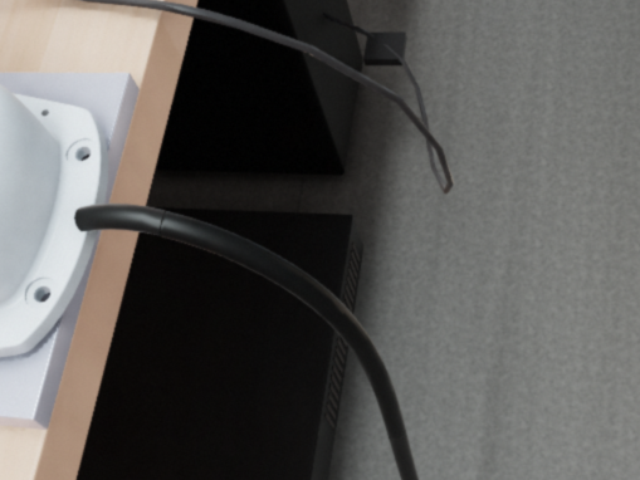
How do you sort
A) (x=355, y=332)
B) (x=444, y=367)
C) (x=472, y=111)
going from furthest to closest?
(x=472, y=111) → (x=444, y=367) → (x=355, y=332)

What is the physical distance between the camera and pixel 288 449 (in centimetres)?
119.6

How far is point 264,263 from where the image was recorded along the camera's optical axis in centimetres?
51.2

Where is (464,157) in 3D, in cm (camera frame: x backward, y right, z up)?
(-143.4, 19.8, 11.3)

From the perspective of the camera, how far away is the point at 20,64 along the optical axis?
2.014 feet

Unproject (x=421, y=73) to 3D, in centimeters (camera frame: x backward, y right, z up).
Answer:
(-151.5, 14.7, 24.1)

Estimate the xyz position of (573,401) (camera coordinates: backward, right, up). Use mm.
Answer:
(-1245, 305, -194)

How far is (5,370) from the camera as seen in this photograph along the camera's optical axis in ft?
1.642

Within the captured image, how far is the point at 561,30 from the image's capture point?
1499 millimetres

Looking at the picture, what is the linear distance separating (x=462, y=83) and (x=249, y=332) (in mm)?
493

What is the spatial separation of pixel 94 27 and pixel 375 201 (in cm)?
84.5

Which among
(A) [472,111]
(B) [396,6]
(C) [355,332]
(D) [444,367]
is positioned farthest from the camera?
(B) [396,6]

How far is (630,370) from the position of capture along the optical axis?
4.098ft

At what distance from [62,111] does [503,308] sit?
866 mm

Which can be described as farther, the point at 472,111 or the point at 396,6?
the point at 396,6

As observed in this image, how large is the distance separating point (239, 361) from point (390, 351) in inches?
7.79

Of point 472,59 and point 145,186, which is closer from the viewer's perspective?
point 145,186

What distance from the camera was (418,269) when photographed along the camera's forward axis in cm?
136.9

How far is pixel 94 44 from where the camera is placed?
0.609 meters

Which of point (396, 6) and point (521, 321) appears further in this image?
point (396, 6)

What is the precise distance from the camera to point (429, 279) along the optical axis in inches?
53.52

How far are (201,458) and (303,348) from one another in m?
0.177

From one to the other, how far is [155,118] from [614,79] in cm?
98.5
